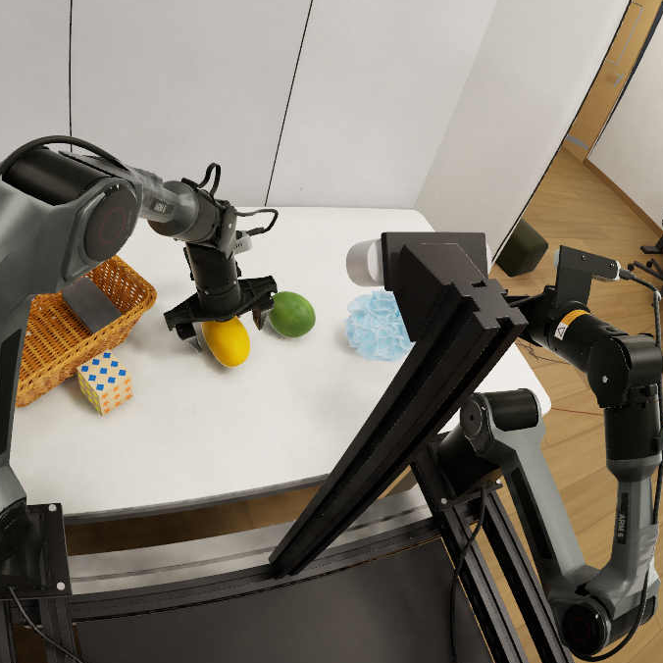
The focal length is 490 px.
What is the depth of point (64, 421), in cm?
60.7
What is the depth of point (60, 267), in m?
0.282
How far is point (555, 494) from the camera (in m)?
0.461
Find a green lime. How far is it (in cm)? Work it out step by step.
Position in the image: (296, 320)
Opposite edges: (287, 337), (297, 293)
Apparent span = sqrt((297 - 287)**2 + (337 - 293)**2) = 45 px
Actual span ~ 7.2 cm
Distance = focal length * actual span / apparent span = 490 * 7.2 / 45 = 78.4 cm
